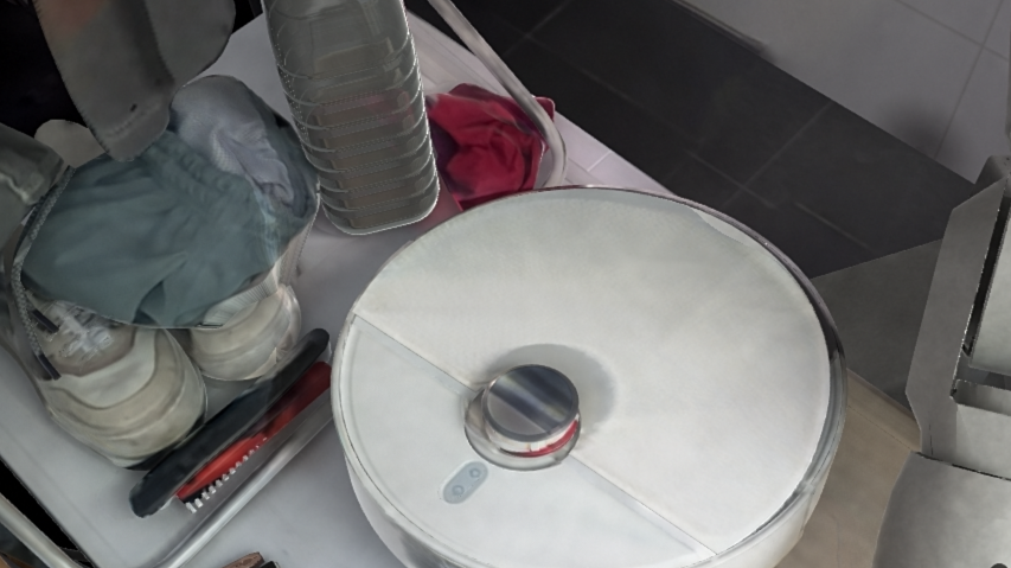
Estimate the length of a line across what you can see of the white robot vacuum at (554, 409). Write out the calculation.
Physical size ≈ 34.0 cm
Opposite edges: (332, 409), (846, 409)
Size in pixels = 846 − 332 = 514 px
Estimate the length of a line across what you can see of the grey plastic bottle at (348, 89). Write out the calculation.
Physical size ≈ 9.9 cm
Opposite edges: (288, 105), (420, 72)
Size in pixels = √((420 − 288)² + (105 − 72)²) = 136 px
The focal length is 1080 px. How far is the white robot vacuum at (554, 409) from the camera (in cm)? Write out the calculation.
Depth = focal length × physical size / size in pixels = 1080 × 34.0 / 514 = 71.4 cm
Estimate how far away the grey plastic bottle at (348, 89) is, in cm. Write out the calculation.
Depth = focal length × physical size / size in pixels = 1080 × 9.9 / 136 = 78.6 cm
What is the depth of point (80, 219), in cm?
79.8
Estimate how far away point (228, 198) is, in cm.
77.7
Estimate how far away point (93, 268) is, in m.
0.79
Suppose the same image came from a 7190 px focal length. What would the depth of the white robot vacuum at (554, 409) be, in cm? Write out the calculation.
Depth = focal length × physical size / size in pixels = 7190 × 34.0 / 514 = 475.6 cm
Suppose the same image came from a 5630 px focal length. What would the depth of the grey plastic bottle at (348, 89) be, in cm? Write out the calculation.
Depth = focal length × physical size / size in pixels = 5630 × 9.9 / 136 = 409.8 cm
